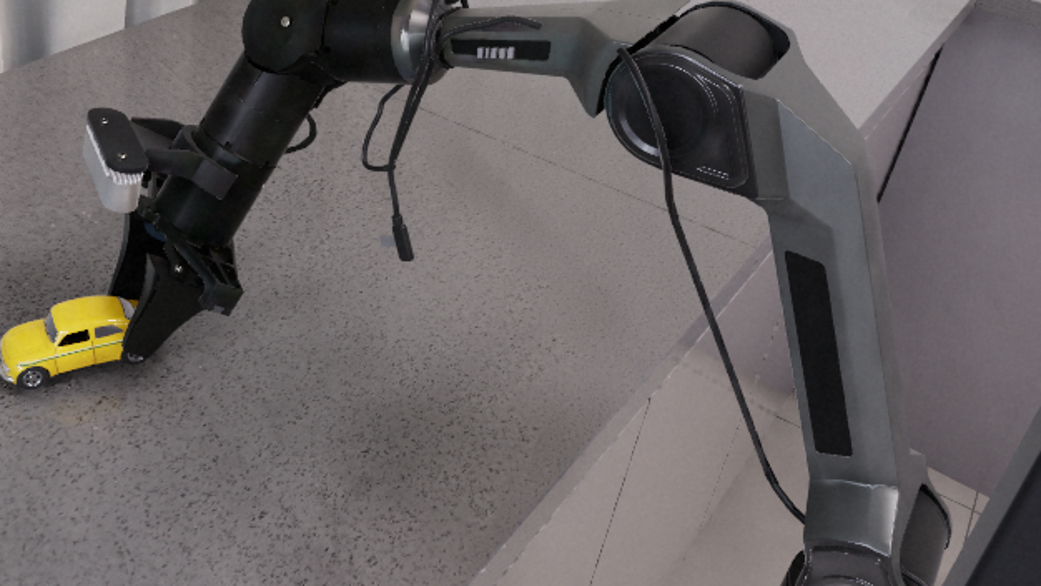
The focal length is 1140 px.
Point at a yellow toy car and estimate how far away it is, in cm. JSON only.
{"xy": [44, 345], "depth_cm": 73.2}
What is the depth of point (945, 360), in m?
1.923
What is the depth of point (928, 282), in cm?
189.6
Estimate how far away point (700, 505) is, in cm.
156.8
